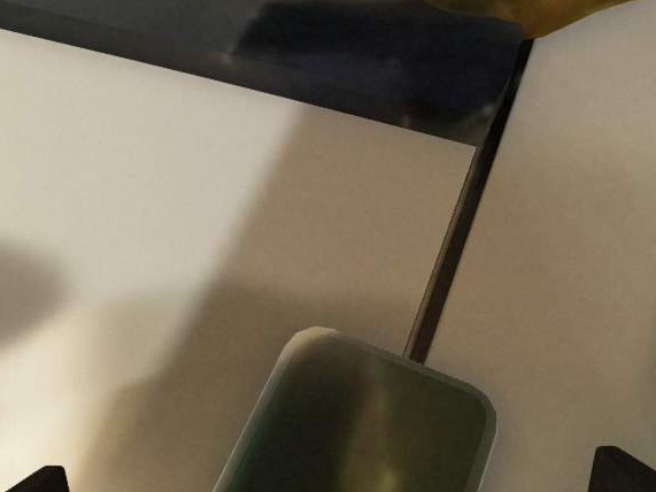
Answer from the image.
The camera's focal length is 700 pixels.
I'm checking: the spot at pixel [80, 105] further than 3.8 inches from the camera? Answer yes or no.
yes
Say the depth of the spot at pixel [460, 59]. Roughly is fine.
The depth of the spot at pixel [460, 59] is 8 inches.
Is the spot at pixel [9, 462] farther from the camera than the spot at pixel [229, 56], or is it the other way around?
Measured from the camera, the farther of the spot at pixel [9, 462] and the spot at pixel [229, 56] is the spot at pixel [229, 56].
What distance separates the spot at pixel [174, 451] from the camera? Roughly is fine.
The camera depth at the spot at pixel [174, 451] is 6 inches.
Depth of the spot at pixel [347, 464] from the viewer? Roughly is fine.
From the lens, the spot at pixel [347, 464] is about 5 inches away.
